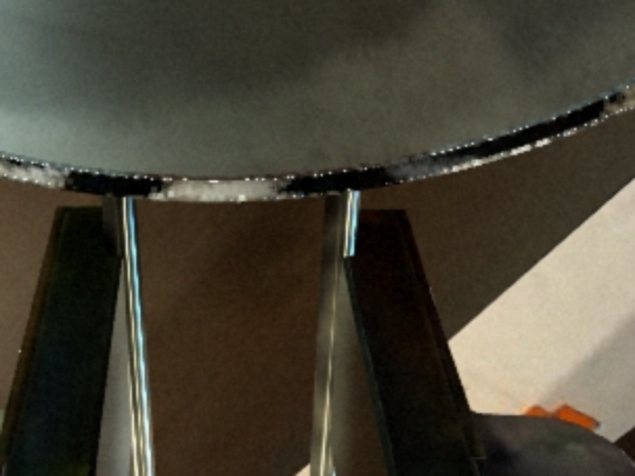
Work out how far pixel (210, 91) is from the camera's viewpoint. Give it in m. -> 0.080m
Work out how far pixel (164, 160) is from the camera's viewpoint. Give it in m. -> 0.077m
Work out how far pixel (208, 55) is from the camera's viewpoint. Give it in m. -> 0.080m
